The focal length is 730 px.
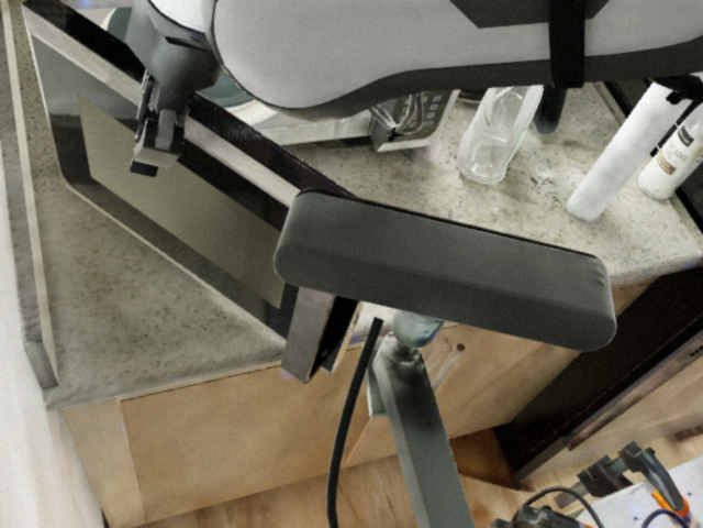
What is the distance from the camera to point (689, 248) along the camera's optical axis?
3.325 feet

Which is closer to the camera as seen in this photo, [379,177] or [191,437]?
[379,177]

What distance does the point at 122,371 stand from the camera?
77.4 centimetres

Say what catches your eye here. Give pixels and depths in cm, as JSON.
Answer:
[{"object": "clear spray bottle", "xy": [500, 139], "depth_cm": 92.4}, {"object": "white tube", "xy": [638, 146], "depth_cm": 87.4}]

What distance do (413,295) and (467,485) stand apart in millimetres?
1421

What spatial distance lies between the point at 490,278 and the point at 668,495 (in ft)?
2.00

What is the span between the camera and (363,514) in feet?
5.25

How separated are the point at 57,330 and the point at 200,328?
15.0 cm

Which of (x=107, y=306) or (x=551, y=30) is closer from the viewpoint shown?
(x=551, y=30)

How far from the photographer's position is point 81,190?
0.81m

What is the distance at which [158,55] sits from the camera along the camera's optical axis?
0.48 m

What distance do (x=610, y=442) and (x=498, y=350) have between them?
60.0 centimetres

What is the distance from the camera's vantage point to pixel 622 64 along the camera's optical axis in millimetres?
293

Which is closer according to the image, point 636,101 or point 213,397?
point 213,397

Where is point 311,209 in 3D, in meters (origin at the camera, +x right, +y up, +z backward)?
(-0.020, 0.028, -0.373)

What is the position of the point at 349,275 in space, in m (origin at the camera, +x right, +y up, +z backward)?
(-0.001, -0.006, -0.362)

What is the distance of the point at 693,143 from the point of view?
95.6cm

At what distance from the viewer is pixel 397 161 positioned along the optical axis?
1.00 m
